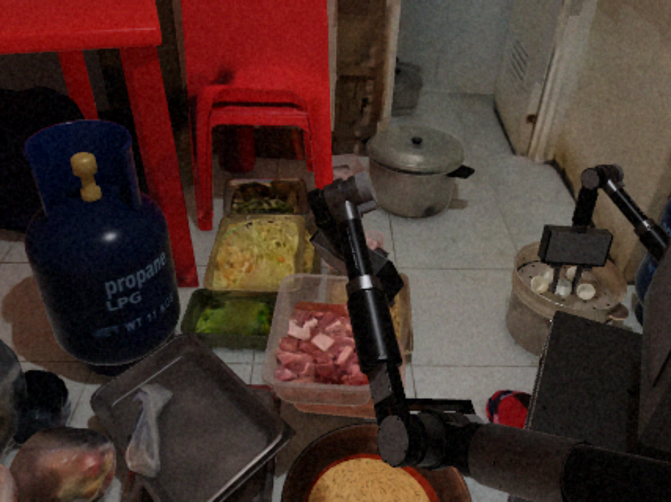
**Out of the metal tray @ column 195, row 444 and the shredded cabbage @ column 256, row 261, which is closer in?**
The metal tray.

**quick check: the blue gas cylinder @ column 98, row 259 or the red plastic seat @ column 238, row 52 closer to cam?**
The blue gas cylinder.

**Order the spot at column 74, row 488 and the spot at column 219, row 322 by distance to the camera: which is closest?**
The spot at column 74, row 488.

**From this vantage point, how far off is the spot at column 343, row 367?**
Approx. 1.36 metres.

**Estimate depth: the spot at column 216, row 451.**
Approx. 1.24 metres.

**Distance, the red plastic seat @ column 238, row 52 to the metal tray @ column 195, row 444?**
Approx. 1.01 metres.

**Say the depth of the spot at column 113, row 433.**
Approx. 1.25 metres.

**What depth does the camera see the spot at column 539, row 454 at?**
Approx. 0.57 metres.

